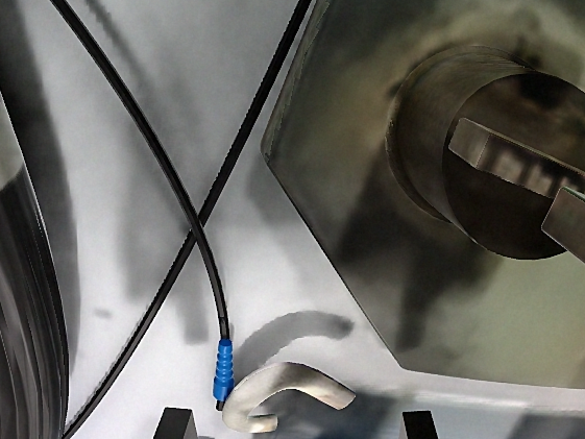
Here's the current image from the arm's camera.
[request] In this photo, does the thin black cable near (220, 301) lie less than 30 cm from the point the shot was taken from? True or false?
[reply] true
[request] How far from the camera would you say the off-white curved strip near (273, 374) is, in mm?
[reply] ~148 mm
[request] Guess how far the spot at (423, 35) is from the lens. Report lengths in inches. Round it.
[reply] ~5 in
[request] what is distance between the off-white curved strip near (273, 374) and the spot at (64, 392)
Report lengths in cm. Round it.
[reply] ~6 cm
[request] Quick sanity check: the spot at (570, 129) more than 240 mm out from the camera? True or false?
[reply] false
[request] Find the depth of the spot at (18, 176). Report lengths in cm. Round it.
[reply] ~11 cm
